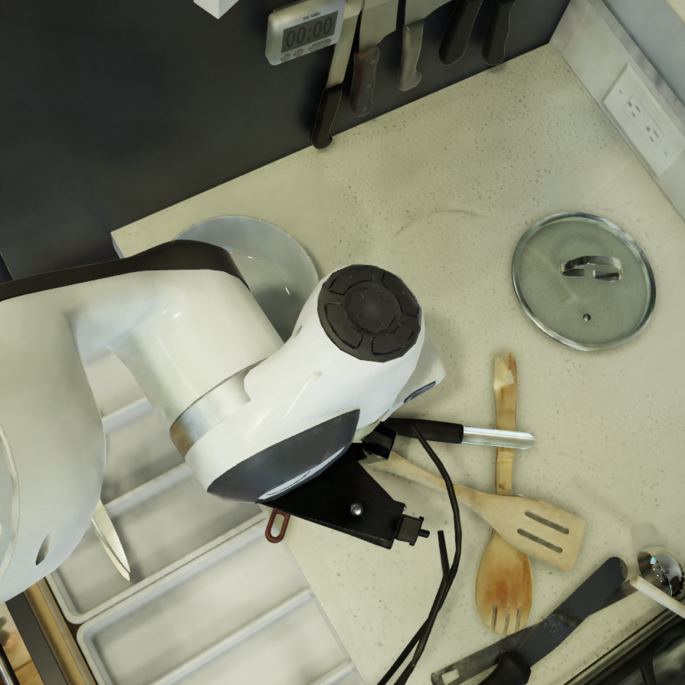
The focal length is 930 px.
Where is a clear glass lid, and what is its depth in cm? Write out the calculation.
Location: (592, 290)
Edge pixels: (529, 227), (637, 335)
Size in the image = sqrt((637 - 529)**2 + (335 - 227)**2) = 153 px
True size ~ 18.0 cm
Depth = focal length * true size / size in the image = 930 * 18.0 / 153 = 109.4 cm
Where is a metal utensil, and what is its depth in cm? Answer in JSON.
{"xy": [473, 668], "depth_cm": 92.4}
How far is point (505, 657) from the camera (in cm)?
92.1
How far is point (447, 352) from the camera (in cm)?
104.8
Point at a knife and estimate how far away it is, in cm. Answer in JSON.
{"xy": [339, 57], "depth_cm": 95.2}
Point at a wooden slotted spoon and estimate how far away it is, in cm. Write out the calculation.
Location: (500, 559)
Edge pixels: (495, 633), (513, 545)
Size in the image = sqrt((513 - 495)**2 + (633 - 545)**2) = 90 px
True size ~ 8.9 cm
Depth = focal length * true size / size in the image = 930 * 8.9 / 90 = 92.0 cm
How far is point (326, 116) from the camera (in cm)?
103.2
